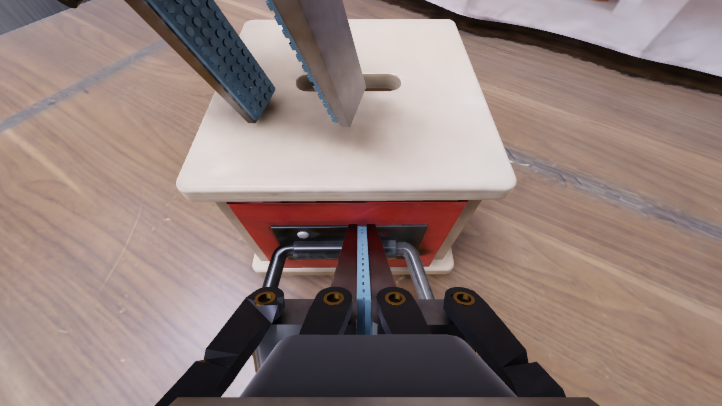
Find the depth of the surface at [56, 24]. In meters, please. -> 0.418 meters
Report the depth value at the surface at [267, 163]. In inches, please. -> 5.0 inches
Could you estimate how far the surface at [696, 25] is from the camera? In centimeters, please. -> 29.2 centimeters
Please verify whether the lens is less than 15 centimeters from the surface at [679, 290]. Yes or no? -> no
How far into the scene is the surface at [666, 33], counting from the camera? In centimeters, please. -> 30.3 centimeters
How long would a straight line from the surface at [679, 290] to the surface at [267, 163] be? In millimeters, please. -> 299 millimeters
